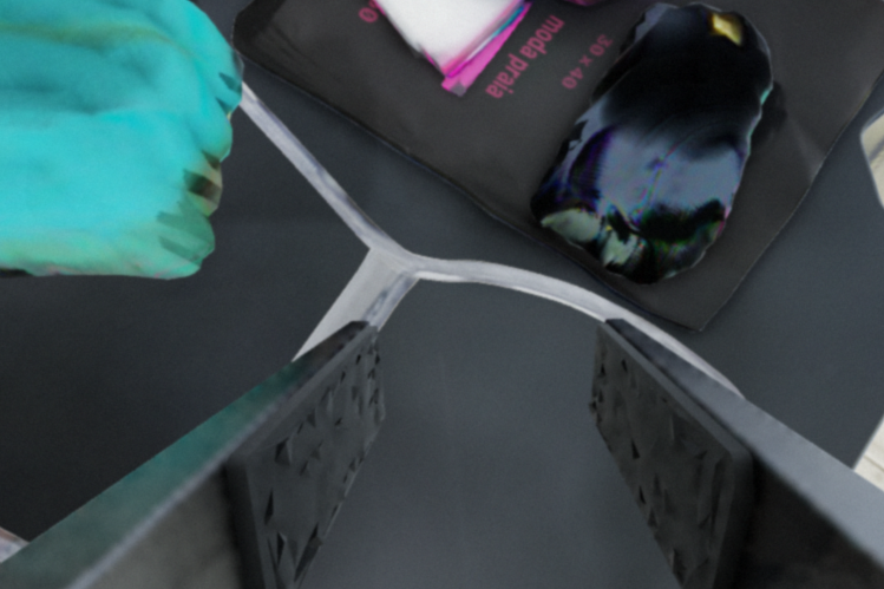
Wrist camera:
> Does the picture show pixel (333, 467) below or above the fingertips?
below
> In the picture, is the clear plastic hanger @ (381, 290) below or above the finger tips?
above
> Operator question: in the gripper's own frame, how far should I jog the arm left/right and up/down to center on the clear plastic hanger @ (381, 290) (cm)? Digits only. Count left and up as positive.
7.0, -1.6
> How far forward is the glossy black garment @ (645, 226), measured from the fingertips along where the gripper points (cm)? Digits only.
18.0
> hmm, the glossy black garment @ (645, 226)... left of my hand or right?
right
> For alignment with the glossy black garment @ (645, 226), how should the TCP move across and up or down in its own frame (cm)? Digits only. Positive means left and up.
-9.9, 2.7
